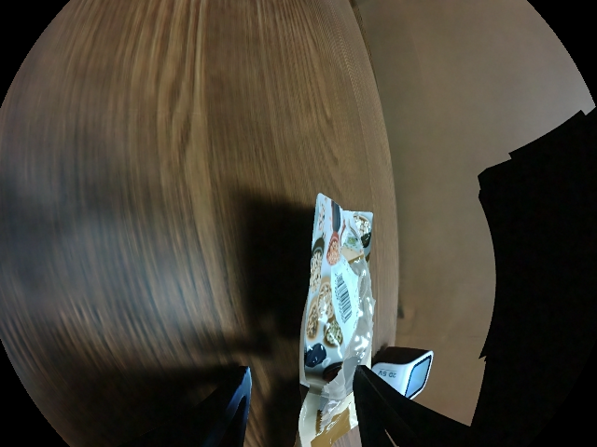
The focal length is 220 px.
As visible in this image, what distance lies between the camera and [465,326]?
0.333m

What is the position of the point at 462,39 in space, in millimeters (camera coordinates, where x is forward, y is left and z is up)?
(222, -304, 342)

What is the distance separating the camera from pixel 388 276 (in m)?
0.329

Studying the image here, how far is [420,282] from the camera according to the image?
38.5 centimetres

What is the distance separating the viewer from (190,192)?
0.243 ft

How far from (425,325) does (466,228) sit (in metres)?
0.226

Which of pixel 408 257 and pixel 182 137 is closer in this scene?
pixel 182 137

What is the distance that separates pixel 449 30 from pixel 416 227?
0.407 m

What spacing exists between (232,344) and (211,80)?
118 mm

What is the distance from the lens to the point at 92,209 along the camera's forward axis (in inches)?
1.76

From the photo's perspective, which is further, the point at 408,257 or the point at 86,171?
the point at 408,257

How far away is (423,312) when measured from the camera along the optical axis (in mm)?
389

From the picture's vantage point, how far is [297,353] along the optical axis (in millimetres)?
124

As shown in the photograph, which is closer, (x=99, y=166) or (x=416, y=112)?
(x=99, y=166)

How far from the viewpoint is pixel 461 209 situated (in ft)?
1.038

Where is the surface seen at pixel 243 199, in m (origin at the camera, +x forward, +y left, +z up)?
(0.095, 0.024, 0.011)

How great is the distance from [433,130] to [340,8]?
27.6 centimetres
